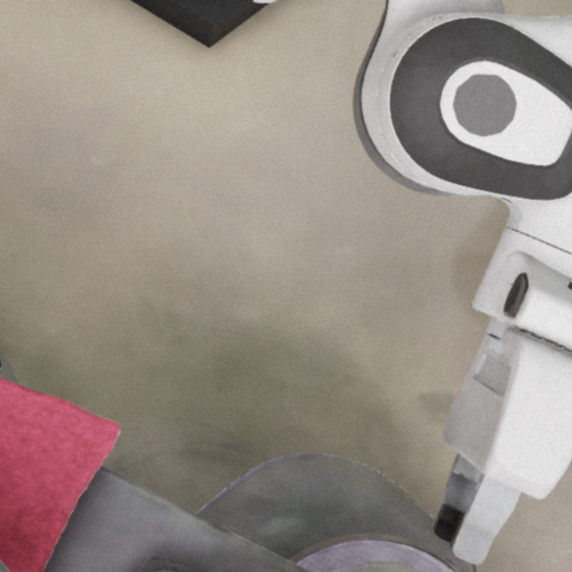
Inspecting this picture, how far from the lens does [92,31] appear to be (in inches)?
94.83

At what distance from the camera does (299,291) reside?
225.9cm

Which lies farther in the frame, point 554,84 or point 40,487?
point 554,84

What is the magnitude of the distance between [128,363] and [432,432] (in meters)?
0.191

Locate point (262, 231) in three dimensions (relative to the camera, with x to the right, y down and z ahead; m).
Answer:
(-0.015, -0.035, 2.294)

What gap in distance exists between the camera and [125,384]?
7.134ft

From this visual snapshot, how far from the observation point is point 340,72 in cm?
242.1

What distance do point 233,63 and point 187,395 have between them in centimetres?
31.9

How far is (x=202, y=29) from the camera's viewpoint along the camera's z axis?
2409 mm

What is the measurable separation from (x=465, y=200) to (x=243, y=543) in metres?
0.715

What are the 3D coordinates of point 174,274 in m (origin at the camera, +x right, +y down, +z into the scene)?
(-0.070, -0.008, 2.252)

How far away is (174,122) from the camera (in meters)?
2.356

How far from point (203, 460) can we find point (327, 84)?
1.212ft

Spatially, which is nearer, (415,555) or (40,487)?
(40,487)

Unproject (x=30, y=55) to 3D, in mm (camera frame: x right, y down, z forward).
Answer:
(-170, -153, 2381)

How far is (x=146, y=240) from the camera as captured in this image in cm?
226.9

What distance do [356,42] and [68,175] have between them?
256 millimetres

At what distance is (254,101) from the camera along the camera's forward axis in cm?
238.5

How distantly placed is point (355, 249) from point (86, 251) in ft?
0.575

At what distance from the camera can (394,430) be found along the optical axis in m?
2.184
